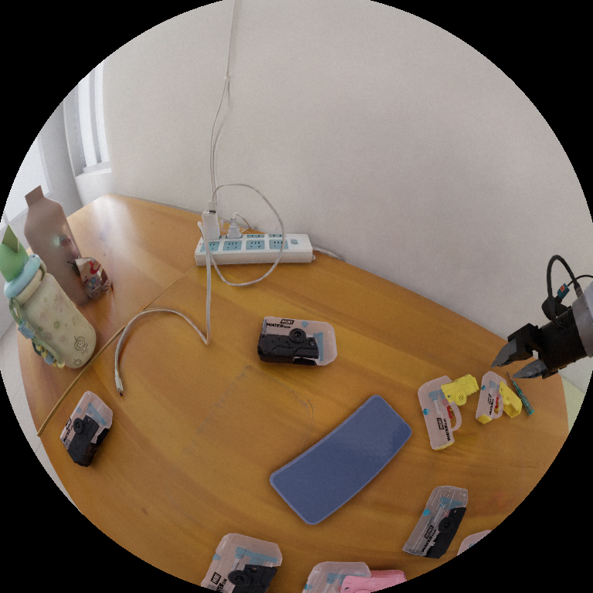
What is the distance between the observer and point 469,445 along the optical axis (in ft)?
0.553

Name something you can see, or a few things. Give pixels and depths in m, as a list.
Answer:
- cream flask (66, 347): 0.150 m
- white charging cable (202, 230): 0.221 m
- black water gun (93, 416): 0.133 m
- mobile phone (374, 435): 0.186 m
- yellow water gun (445, 394): 0.204 m

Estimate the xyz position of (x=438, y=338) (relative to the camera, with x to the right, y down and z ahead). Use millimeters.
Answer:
(242, 72, 296)

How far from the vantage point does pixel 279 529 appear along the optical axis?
0.114m

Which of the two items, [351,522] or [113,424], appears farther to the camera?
[113,424]

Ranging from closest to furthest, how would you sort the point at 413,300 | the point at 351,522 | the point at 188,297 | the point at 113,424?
the point at 351,522
the point at 113,424
the point at 188,297
the point at 413,300

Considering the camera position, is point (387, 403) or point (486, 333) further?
point (486, 333)

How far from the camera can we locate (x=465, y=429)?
7.31 inches

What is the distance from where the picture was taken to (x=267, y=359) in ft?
0.772

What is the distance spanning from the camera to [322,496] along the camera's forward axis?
0.138 m

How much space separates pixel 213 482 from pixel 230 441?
5.2 cm

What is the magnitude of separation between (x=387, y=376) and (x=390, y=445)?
0.095 meters

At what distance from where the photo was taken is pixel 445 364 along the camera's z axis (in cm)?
26.2

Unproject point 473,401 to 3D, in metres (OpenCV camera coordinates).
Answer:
(0.274, 0.163, 0.214)

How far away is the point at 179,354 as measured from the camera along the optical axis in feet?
0.785

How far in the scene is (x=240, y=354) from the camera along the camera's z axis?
25.2cm

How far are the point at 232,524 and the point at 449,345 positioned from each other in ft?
1.297

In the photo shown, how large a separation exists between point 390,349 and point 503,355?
0.182m
